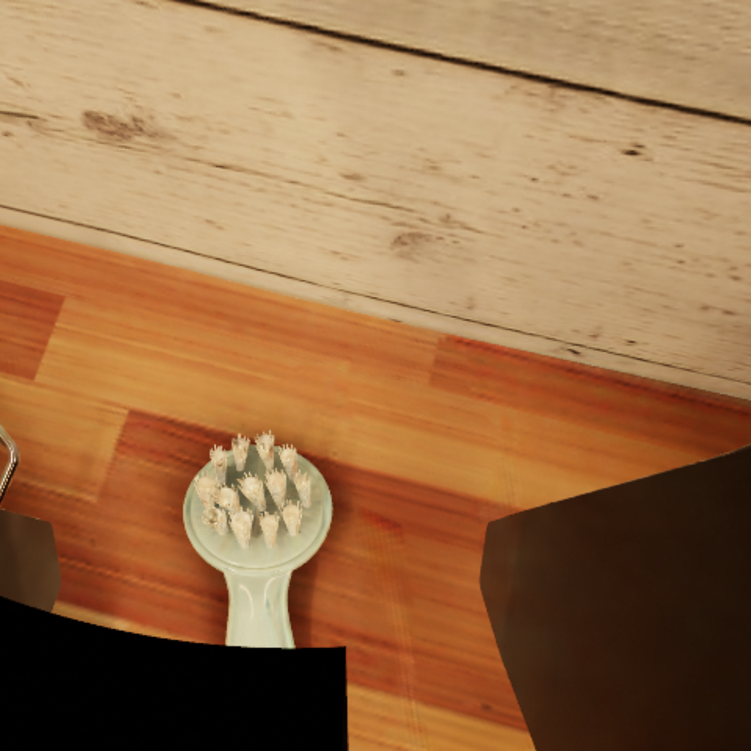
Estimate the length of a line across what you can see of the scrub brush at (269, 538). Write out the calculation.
Real span ~ 3.6 cm
Endpoints: (189, 538), (325, 538)
Span in the image = 325 - 189 = 136 px
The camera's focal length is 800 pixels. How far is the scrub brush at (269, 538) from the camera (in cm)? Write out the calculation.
Distance from the camera = focal length * real span / span in the image = 800 * 3.6 / 136 = 21.2 cm
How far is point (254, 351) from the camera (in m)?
0.247
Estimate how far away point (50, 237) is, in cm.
25.8
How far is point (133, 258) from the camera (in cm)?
25.6
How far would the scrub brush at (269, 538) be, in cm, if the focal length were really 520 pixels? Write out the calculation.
Distance from the camera = focal length * real span / span in the image = 520 * 3.6 / 136 = 13.8 cm
